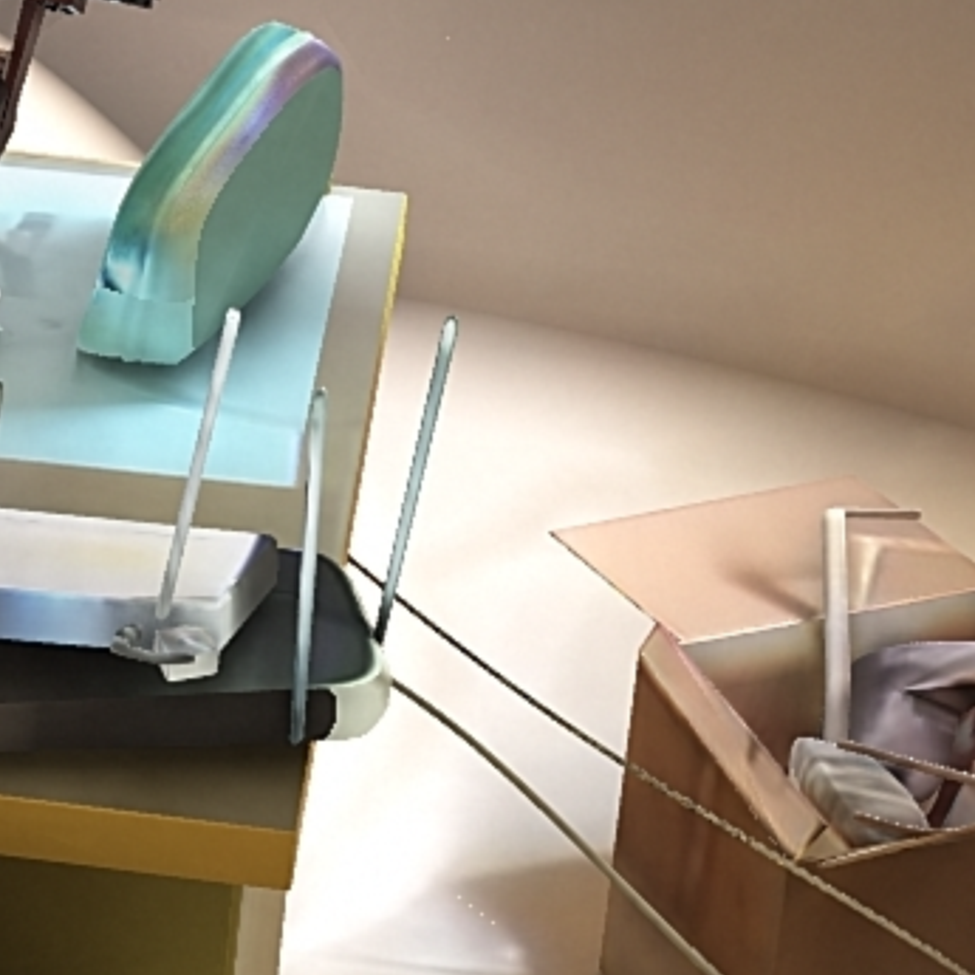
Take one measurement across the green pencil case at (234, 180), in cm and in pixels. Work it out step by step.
True size ≈ 19.5 cm
Opposite edges: (118, 355), (325, 45)
Size in pixels = √((325 - 118)² + (355 - 45)²) = 373 px
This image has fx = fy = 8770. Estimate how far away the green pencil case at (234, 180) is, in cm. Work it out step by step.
Depth = focal length · true size / size in pixels = 8770 · 19.5 / 373 = 458.5 cm
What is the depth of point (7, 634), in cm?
397.9
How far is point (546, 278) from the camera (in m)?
5.944
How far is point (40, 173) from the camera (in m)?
4.485
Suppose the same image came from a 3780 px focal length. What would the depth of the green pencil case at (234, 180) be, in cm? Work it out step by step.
Depth = focal length · true size / size in pixels = 3780 · 19.5 / 373 = 197.6 cm
